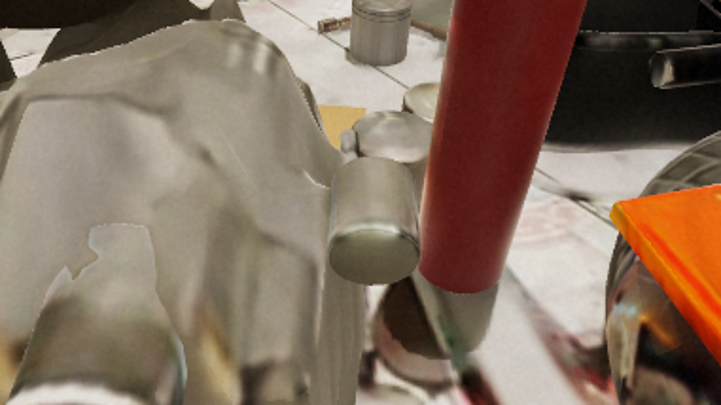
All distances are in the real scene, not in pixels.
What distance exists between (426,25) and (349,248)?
1.348 feet

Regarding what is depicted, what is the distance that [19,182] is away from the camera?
8.26 inches

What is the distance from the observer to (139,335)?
0.622ft

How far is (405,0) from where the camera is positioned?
0.53 m

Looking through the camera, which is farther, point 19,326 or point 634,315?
point 634,315

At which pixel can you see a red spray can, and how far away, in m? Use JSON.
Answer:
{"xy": [483, 101], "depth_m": 0.268}

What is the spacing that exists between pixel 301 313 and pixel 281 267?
1.9 centimetres

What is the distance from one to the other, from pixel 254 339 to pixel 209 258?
1.28 inches

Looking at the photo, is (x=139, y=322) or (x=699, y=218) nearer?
(x=139, y=322)

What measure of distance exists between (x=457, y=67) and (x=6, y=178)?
183 millimetres

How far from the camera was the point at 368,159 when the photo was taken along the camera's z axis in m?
0.26

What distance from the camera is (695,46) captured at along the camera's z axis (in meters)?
0.39

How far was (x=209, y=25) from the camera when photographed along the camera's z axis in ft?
0.90

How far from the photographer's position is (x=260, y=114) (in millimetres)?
259

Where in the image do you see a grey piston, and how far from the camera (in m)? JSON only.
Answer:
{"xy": [390, 21], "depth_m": 0.523}

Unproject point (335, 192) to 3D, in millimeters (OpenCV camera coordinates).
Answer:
(-10, -4, 254)

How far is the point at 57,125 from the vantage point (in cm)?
21.5

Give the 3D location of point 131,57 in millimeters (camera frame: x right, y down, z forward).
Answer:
(-94, -59, 247)

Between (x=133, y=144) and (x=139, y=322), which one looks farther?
(x=133, y=144)
